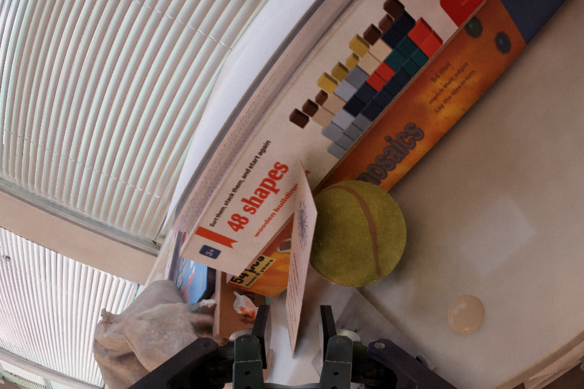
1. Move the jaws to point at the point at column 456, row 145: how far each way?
The offset is 103 millimeters to the right and 110 millimeters up.
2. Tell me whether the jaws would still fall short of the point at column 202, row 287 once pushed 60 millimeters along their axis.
Yes.
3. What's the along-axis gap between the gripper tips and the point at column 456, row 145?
The point at column 456, row 145: 12 millimeters.
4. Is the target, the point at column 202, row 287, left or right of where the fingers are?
Confirmed: left.
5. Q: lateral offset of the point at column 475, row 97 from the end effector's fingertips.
117 millimeters to the right, roughly.
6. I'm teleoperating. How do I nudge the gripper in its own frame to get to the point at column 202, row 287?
The TCP reaches the point at column 202, row 287 after a tool-frame translation of 94 millimeters to the left, 24 millimeters down and 98 millimeters forward.
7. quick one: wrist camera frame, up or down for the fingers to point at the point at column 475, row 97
Up in the wrist-cam view.
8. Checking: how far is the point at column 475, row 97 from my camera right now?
It's 162 millimeters away.
